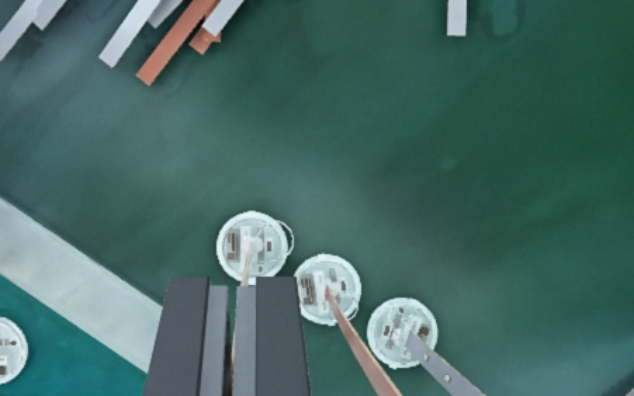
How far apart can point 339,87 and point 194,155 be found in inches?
3.83

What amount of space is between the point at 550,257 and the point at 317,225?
0.14 metres

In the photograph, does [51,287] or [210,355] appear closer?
[210,355]

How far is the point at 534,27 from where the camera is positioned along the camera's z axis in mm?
403

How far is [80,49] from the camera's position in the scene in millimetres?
385

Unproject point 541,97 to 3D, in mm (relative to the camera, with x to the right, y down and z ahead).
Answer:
(135, -61, 403)

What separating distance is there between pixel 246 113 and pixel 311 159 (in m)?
0.05

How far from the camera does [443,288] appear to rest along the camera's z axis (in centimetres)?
40.0

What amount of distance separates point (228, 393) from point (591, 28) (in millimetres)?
379

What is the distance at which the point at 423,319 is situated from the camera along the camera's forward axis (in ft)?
1.30

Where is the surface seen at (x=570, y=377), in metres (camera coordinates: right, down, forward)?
(0.152, 0.108, 0.405)

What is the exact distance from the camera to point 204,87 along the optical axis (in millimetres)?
390

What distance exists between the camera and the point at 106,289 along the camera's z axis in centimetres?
38.6

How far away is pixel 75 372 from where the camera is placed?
38.6cm

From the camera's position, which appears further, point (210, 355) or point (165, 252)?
point (165, 252)

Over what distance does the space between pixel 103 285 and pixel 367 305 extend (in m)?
0.16

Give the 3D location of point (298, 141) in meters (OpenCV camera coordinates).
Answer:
(-0.012, -0.035, 0.394)

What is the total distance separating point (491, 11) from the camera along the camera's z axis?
40.1cm

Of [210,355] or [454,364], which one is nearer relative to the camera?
[210,355]

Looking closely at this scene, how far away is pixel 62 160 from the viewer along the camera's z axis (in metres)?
0.39
